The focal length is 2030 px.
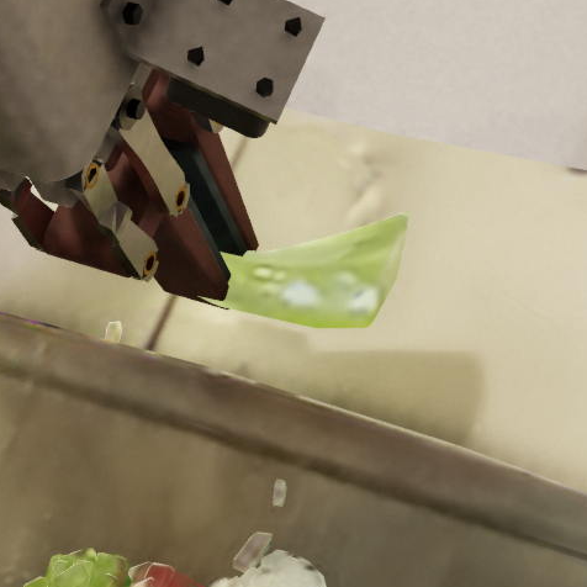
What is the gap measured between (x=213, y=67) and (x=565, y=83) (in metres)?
0.750

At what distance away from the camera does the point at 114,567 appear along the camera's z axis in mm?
534

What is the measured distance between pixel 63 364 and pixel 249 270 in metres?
0.064

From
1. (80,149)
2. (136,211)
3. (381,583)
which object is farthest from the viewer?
(381,583)

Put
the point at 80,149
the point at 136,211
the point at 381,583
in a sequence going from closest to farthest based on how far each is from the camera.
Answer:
the point at 80,149, the point at 136,211, the point at 381,583

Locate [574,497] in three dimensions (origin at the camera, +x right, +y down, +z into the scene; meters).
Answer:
(0.072, 0.052, 0.522)

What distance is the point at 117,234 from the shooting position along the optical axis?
1.523ft

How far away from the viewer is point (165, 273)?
54.3cm

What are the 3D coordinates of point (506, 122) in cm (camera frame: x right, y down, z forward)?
(12.1, -9.7, 115.4)

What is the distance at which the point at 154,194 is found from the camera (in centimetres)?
48.1

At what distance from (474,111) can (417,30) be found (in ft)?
0.224

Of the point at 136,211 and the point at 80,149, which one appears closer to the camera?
the point at 80,149

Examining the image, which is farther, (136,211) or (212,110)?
(136,211)

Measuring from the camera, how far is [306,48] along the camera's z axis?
435mm

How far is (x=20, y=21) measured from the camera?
0.387 metres

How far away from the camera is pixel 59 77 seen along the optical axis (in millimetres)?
408

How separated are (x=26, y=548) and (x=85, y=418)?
4.0 cm

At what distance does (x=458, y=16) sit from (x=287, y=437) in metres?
0.684

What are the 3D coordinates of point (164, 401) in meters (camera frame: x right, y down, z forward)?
(-0.036, 0.030, 0.561)

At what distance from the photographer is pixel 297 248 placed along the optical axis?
548 millimetres

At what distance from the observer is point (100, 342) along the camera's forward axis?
0.573 metres

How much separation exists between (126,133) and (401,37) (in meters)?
0.756
